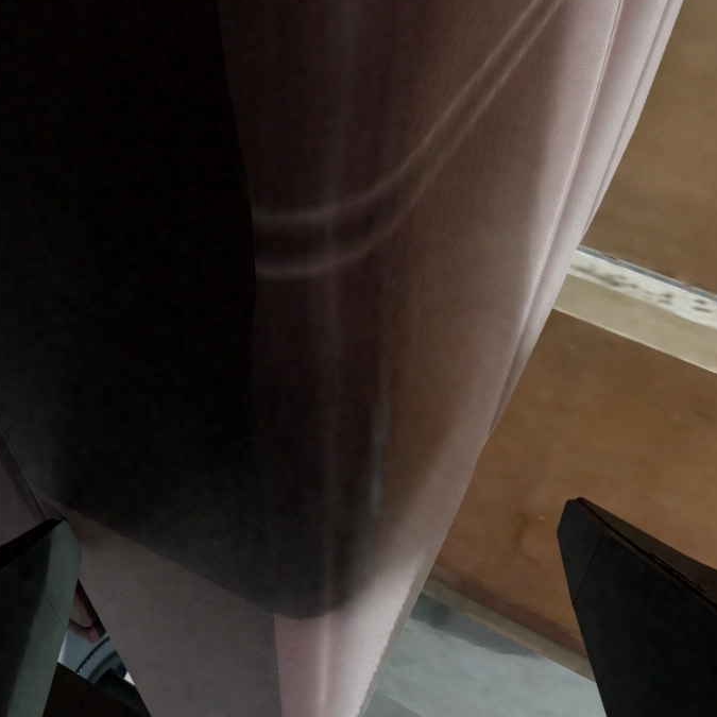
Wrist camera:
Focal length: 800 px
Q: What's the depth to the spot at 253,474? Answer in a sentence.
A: The estimated depth of the spot at 253,474 from the camera is 9.4 cm.
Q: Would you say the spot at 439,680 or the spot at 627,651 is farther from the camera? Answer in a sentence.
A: Looking at the spot at 439,680 and the spot at 627,651, the one further back is the spot at 439,680.
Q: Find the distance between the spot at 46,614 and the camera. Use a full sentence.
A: The camera's distance to the spot at 46,614 comes out to 12.9 cm.
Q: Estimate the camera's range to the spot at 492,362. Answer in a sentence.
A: The distance between the lens and the spot at 492,362 is 18.4 cm.
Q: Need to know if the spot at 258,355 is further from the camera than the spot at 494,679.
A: no
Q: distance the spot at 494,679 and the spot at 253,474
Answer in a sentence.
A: The actual distance between the spot at 494,679 and the spot at 253,474 is close to 109.1 cm.
